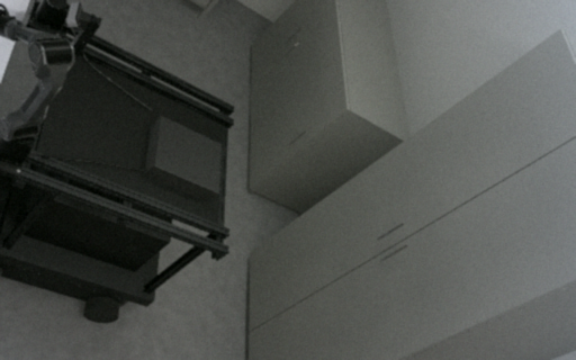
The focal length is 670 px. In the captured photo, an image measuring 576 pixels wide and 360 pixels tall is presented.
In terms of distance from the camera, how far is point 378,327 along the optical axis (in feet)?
8.241

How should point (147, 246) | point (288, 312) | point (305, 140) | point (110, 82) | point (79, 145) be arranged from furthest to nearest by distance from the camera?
point (305, 140), point (288, 312), point (147, 246), point (110, 82), point (79, 145)

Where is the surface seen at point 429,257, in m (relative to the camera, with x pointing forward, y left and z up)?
(2.440, -0.514, -0.281)

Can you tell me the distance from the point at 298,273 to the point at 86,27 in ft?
5.146

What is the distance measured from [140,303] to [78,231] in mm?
430

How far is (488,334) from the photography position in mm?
2220

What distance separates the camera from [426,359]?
237.3 cm

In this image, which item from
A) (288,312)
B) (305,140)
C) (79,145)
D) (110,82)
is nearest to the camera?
(79,145)

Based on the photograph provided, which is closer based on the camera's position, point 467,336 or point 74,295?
point 467,336

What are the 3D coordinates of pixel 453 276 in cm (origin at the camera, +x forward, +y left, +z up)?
(231.2, -57.2, -33.2)

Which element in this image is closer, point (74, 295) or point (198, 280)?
point (74, 295)

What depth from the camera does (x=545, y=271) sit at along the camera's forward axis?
203.1cm

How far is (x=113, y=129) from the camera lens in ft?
7.511

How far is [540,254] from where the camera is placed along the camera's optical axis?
2066mm

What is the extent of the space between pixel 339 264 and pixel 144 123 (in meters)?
1.024

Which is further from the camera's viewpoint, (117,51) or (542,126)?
(117,51)

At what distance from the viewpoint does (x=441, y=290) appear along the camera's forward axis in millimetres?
2332

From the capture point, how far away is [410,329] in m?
2.383

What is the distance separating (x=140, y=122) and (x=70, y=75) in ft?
0.922

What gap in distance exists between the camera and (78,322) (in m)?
2.720

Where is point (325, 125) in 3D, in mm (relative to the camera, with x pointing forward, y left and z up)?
(3330, -187, 271)

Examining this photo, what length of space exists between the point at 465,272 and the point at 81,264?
4.676 ft

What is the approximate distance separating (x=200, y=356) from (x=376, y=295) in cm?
91.7
